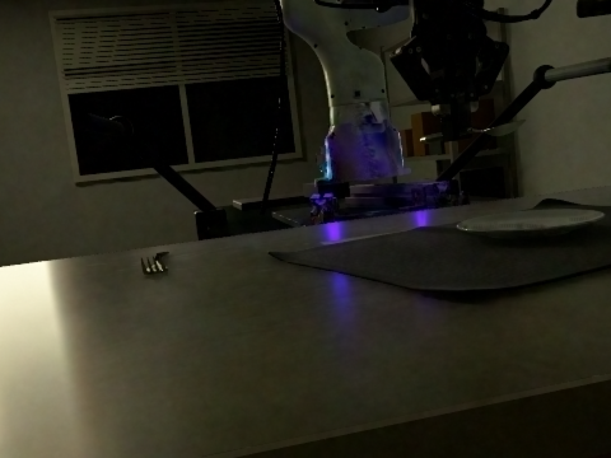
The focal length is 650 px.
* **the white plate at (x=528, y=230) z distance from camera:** 58.1 cm
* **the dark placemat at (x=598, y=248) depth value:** 53.1 cm
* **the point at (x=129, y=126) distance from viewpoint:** 135.2 cm
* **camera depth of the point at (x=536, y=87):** 149.2 cm
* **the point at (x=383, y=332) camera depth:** 37.1 cm
